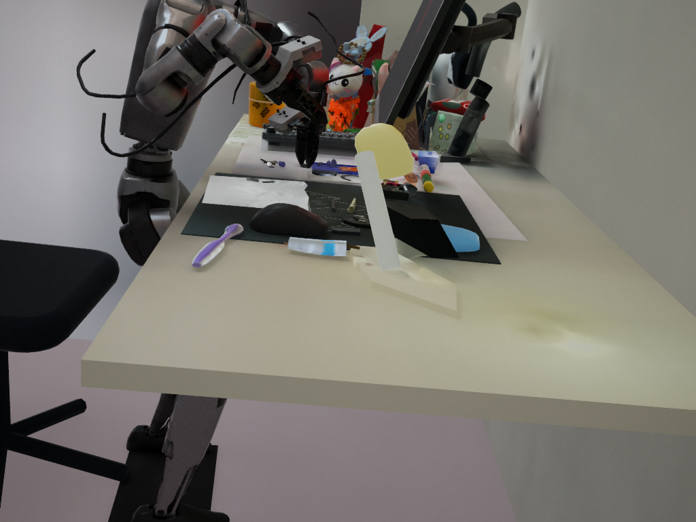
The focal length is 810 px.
Euclidean the white sheet located at (218, 192)–the light blue rabbit holder located at (359, 39) (meters): 0.8
the black computer mouse located at (274, 215) camera distance (meters): 1.3
depth order the white sheet located at (218, 192) vs the light blue rabbit holder located at (359, 39) - farther: light blue rabbit holder
lens-to-point at (142, 262) distance (meters): 1.5
nearest to cam (the point at (173, 41)|the point at (420, 98)): point at (173, 41)
camera-to-point at (234, 34) distance (meters): 1.2
the point at (158, 91) depth value (meters): 1.3
